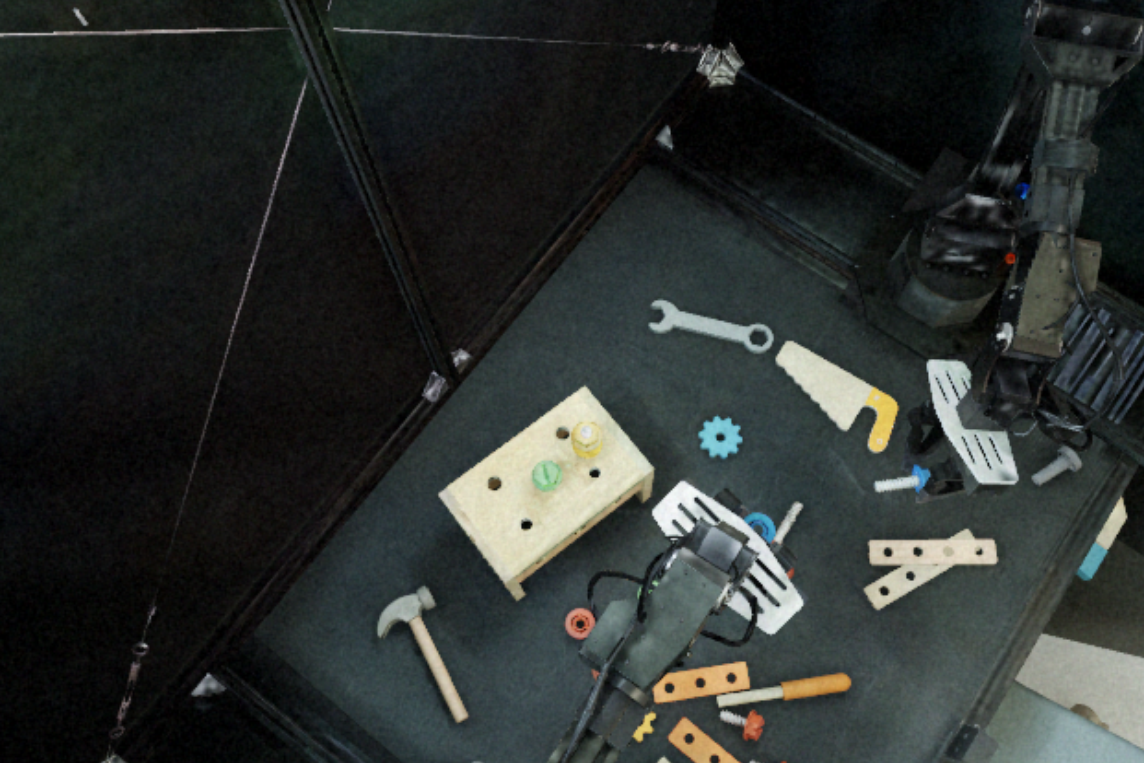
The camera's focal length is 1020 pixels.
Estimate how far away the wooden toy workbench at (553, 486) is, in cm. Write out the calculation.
Physical size ≈ 20.5 cm
Endpoints: (477, 547), (624, 432)
Apparent size = √((624 − 477)² + (547 − 432)²) = 187 px
Distance = focal length × physical size ÷ apparent size = 1020 × 20.5 ÷ 187 = 111.8 cm
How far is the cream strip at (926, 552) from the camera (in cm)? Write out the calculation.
Physical size ≈ 15.1 cm
Endpoints: (869, 552), (996, 552)
Apparent size = 996 − 869 = 127 px
Distance = focal length × physical size ÷ apparent size = 1020 × 15.1 ÷ 127 = 121.3 cm
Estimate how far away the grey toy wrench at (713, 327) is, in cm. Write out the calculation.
Physical size ≈ 14.2 cm
Endpoints: (665, 318), (773, 340)
Apparent size = √((773 − 665)² + (340 − 318)²) = 110 px
Distance = focal length × physical size ÷ apparent size = 1020 × 14.2 ÷ 110 = 131.7 cm
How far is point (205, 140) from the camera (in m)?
0.685
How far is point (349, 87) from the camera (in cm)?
74.0
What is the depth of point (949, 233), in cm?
117.6
